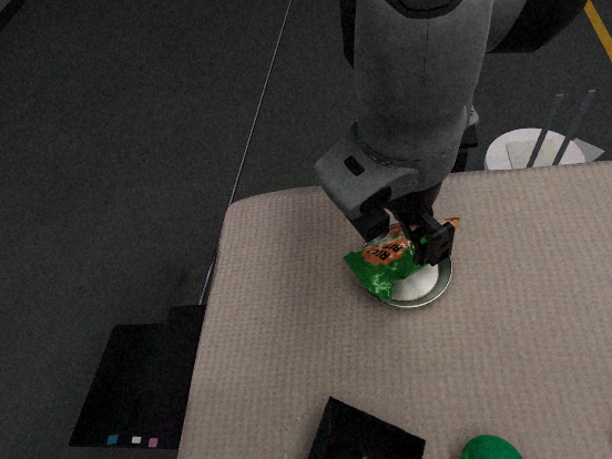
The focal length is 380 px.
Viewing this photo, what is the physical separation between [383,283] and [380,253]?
4.3 cm

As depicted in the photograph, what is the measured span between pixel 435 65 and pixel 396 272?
1.136ft

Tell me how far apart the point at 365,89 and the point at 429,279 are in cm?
38.6

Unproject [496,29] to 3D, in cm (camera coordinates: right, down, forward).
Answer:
(14.4, -15.2, 29.5)

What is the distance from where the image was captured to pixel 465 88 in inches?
10.05

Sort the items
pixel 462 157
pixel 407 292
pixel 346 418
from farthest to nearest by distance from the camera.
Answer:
pixel 462 157 → pixel 407 292 → pixel 346 418

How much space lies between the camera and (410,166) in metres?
0.314

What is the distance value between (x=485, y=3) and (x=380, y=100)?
7.8 centimetres

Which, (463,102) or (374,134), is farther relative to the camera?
(374,134)

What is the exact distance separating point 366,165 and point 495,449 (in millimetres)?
332

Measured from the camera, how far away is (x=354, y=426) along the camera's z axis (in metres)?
0.495

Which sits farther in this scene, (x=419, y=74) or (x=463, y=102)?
(x=463, y=102)

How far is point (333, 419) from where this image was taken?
48.4cm

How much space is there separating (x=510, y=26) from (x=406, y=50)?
0.406 feet

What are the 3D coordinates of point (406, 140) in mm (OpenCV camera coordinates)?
(76, -68, 293)

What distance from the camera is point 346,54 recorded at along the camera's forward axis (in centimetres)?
31.9

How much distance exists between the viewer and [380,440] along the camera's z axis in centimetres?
48.0

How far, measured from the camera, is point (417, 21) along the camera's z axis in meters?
0.214

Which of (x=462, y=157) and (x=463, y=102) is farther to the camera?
(x=462, y=157)

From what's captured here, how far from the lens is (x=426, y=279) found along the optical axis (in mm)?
583

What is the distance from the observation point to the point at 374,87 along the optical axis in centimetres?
26.0

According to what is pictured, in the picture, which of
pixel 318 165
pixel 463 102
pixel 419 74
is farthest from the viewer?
pixel 318 165

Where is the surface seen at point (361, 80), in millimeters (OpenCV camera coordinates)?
(39, -104, 268)
